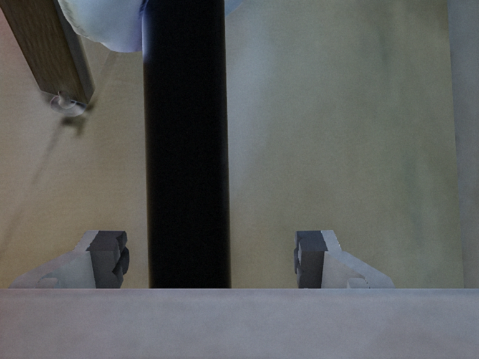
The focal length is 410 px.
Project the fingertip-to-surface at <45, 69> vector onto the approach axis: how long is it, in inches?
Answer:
3.2 inches
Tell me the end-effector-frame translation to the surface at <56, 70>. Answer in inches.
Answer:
left: 3.3 inches, up: 2.2 inches and forward: 3.1 inches
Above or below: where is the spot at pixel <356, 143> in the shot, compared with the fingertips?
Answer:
above
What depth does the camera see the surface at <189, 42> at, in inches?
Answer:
5.8 inches
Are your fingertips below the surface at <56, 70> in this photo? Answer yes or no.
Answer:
yes
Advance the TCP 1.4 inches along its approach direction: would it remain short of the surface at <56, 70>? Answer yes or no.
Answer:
yes
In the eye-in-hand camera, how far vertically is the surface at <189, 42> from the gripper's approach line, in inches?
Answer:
up: 3.0 inches
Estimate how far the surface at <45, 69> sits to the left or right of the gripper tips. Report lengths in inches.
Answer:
left: 3.6 inches
